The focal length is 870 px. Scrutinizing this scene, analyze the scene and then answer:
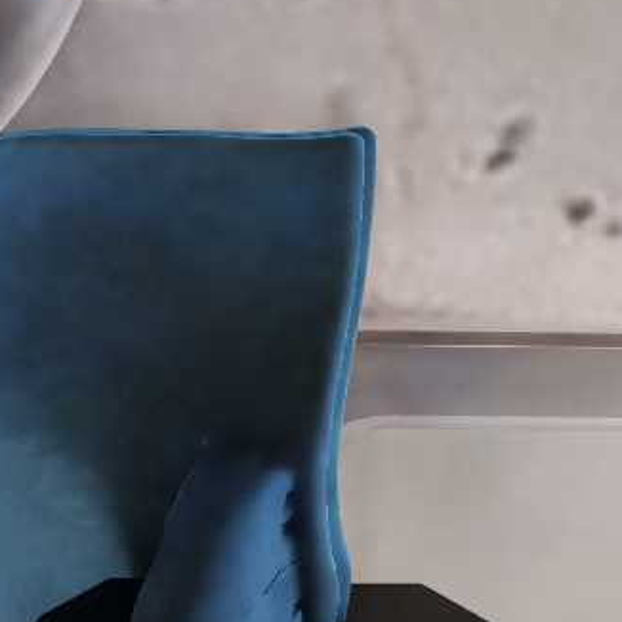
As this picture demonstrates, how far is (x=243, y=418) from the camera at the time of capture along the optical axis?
0.071 metres

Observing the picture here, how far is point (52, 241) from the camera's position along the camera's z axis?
79 millimetres

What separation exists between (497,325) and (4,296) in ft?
0.227

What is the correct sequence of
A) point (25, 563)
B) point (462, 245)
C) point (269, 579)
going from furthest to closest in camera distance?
point (462, 245), point (25, 563), point (269, 579)

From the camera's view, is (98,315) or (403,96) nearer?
(98,315)

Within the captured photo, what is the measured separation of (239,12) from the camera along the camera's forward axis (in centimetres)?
10.6

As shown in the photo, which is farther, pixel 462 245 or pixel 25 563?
pixel 462 245

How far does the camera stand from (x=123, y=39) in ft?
0.350

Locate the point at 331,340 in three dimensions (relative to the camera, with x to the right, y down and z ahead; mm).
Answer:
(2, 2, 68)

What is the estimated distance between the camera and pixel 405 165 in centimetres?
11.5

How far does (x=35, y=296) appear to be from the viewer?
82 mm

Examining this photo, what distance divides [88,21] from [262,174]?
5.0 centimetres

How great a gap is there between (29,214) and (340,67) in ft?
0.159

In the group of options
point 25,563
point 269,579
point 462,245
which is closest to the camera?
point 269,579

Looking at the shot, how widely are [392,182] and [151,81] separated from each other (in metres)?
0.034

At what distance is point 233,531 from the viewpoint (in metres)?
0.065

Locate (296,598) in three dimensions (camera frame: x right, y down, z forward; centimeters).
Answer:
(-0.1, 2.3, 7.2)

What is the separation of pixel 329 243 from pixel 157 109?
0.051 m

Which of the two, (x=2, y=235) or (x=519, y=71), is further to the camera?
(x=519, y=71)

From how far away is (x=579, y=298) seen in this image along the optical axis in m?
0.123

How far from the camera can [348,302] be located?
68 millimetres

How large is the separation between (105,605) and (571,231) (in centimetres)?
7.7

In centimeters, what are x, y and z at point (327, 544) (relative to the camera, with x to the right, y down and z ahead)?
(0.1, 1.8, 7.0)
